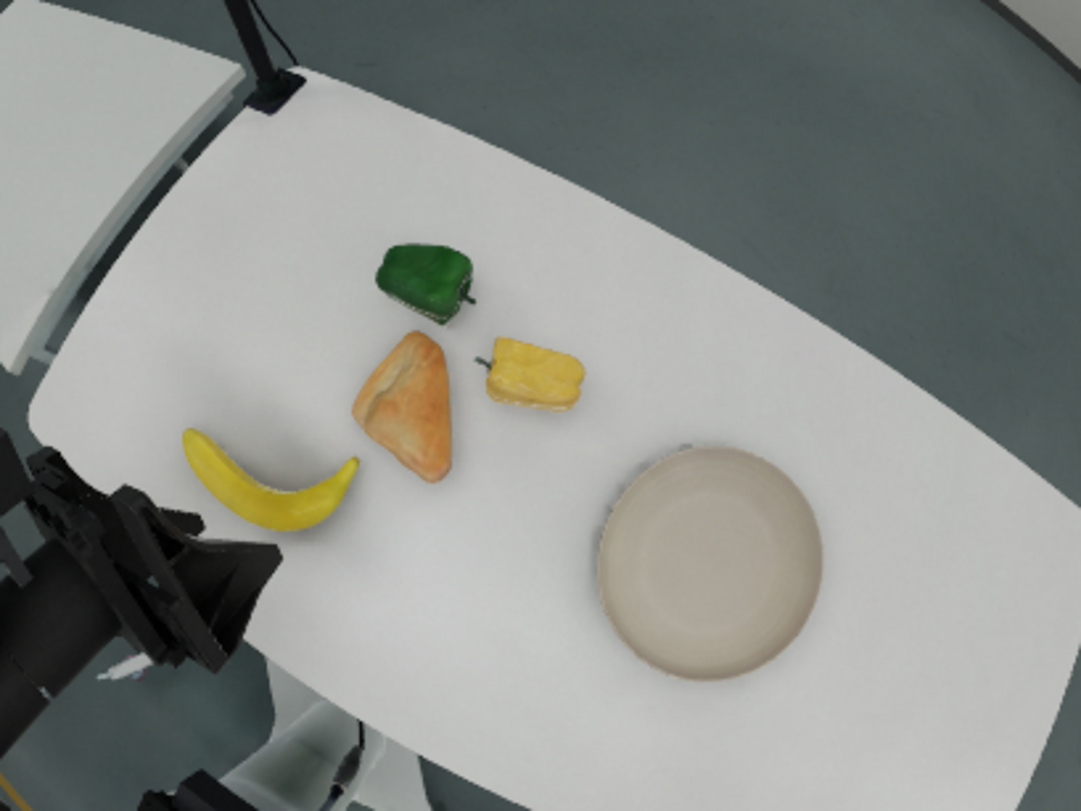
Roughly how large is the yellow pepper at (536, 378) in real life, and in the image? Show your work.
Physical size ~ 10.0 cm
Edge pixels: (473, 361), (581, 391)
Apparent size = sqrt((581 - 473)**2 + (391 - 361)**2) = 112 px
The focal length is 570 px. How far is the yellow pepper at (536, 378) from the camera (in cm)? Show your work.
Depth = focal length * physical size / apparent size = 570 * 10.0 / 112 = 50.9 cm
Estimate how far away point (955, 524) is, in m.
0.55
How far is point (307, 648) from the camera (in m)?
0.45
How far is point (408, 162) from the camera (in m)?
0.61
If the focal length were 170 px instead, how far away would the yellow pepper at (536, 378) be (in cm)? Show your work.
Depth = focal length * physical size / apparent size = 170 * 10.0 / 112 = 15.2 cm
